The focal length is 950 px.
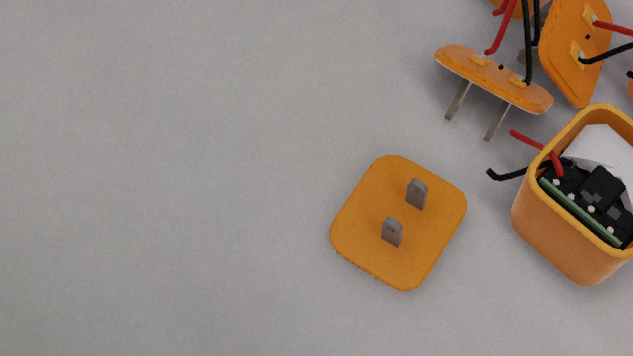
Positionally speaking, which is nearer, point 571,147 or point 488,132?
point 571,147

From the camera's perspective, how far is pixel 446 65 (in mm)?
250

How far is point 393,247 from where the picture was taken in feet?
0.83

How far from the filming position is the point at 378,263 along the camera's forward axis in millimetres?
253

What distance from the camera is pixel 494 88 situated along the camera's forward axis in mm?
246

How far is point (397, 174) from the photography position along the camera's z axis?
262mm

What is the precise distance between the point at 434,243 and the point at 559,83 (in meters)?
0.06

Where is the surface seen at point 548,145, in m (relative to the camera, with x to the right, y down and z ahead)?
(0.057, -0.008, 0.231)

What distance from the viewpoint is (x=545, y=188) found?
0.757ft

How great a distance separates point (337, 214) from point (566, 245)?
0.06 m

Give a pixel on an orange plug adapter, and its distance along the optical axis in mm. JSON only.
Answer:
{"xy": [607, 169], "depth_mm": 230}

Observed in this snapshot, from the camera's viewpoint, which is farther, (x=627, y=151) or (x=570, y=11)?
(x=570, y=11)

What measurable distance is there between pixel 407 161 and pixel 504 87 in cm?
3.4

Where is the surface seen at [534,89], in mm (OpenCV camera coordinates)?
(61, -25, 263)

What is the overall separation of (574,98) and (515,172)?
0.127ft

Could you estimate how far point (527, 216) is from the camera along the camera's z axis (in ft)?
0.79

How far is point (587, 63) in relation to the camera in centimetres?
26.1

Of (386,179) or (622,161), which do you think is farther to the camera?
(386,179)
